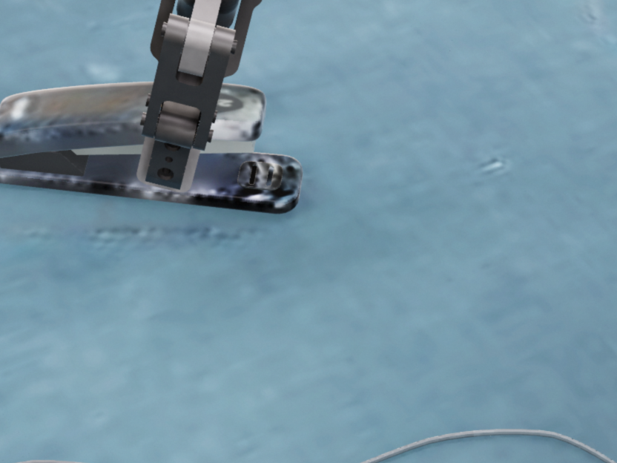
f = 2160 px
How far away does point (214, 204) sit from the point where this was shot?
Answer: approx. 887 millimetres
How far away does point (70, 165) sit from the point where this was shot?
Answer: approx. 887 millimetres
Measure how far point (212, 67) and point (251, 130) are from each other.
Answer: approx. 96 millimetres
Say the depth of point (238, 125).
Answer: approx. 862 millimetres
How far is point (423, 441) away from point (214, 204)?
Answer: approx. 148 millimetres
Please compute the straight-line distance between point (70, 165) and point (74, 121).
Answer: approx. 23 millimetres
